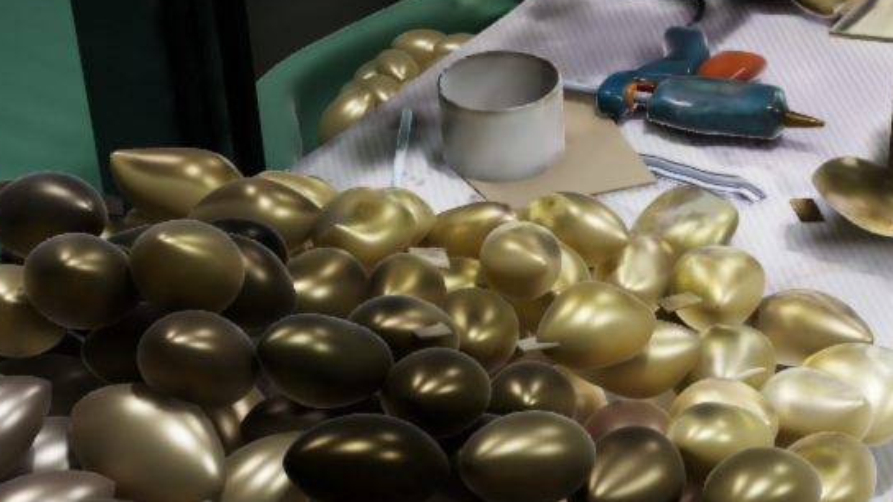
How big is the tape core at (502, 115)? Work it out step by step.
True span ≈ 8.6 cm
Edges: (440, 121), (562, 111)
Apparent span = sqrt((562 - 440)^2 + (121 - 111)^2) = 122 px
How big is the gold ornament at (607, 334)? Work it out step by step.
True span ≈ 5.5 cm
Edges: (550, 306), (639, 351)
Apparent span = sqrt((639 - 550)^2 + (351 - 306)^2) = 100 px
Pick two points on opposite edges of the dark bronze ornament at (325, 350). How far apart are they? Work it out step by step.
True span ≈ 4.2 cm
Edges: (312, 406), (334, 316)
Apparent span = sqrt((334 - 312)^2 + (406 - 316)^2) = 93 px
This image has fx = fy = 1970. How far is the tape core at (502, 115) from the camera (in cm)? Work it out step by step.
Distance = focal length * true span / apparent span = 1970 * 8.6 / 122 = 138.9 cm
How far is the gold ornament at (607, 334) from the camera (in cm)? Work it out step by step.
Distance = focal length * true span / apparent span = 1970 * 5.5 / 100 = 108.3 cm
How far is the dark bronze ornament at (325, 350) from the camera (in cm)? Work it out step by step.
Distance = focal length * true span / apparent span = 1970 * 4.2 / 93 = 89.0 cm
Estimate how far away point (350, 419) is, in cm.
85.2
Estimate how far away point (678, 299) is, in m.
1.092
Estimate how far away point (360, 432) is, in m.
0.842
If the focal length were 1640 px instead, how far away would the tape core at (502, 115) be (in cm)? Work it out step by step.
Distance = focal length * true span / apparent span = 1640 * 8.6 / 122 = 115.6 cm
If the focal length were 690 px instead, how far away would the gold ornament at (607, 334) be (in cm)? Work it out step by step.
Distance = focal length * true span / apparent span = 690 * 5.5 / 100 = 38.0 cm
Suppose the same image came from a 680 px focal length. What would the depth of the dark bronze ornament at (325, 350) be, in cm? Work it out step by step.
Distance = focal length * true span / apparent span = 680 * 4.2 / 93 = 30.7 cm
